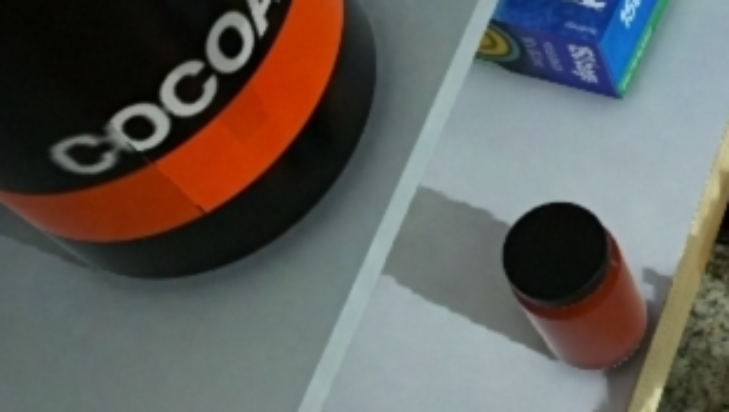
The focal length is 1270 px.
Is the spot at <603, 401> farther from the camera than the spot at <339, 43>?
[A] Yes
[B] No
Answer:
[A] Yes
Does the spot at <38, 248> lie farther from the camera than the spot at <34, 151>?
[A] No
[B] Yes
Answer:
[B] Yes
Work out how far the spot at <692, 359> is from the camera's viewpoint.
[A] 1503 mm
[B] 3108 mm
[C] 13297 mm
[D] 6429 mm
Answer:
[A] 1503 mm
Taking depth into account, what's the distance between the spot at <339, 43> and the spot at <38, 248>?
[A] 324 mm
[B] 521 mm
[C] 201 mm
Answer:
[C] 201 mm
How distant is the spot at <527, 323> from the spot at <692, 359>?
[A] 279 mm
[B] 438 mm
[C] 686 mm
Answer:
[C] 686 mm
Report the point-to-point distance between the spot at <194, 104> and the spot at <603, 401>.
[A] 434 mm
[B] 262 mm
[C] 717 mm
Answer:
[A] 434 mm
